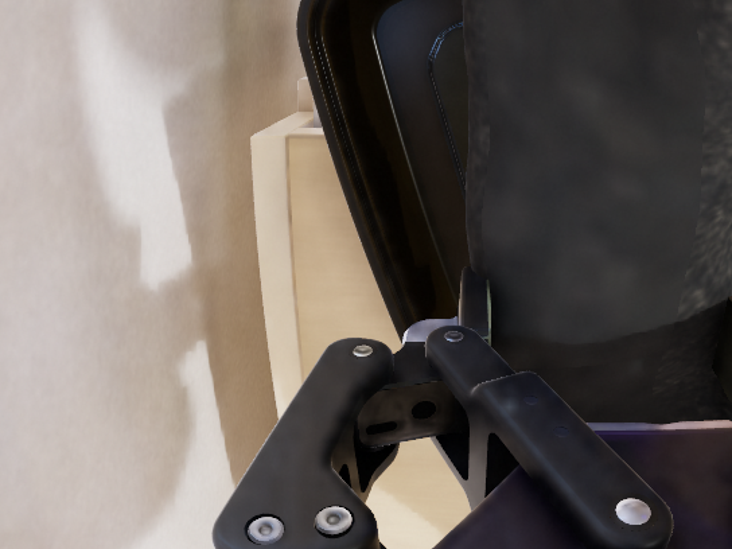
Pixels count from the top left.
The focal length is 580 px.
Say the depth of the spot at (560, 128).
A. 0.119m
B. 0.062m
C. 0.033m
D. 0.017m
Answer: A
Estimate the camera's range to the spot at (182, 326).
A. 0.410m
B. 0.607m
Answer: A
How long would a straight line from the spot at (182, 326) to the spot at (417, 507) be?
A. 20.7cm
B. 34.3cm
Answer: A
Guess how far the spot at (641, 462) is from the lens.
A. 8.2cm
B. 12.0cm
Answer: A
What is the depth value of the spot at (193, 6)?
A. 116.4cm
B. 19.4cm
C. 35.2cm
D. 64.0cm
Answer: C
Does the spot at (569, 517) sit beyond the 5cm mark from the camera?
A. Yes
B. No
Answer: A
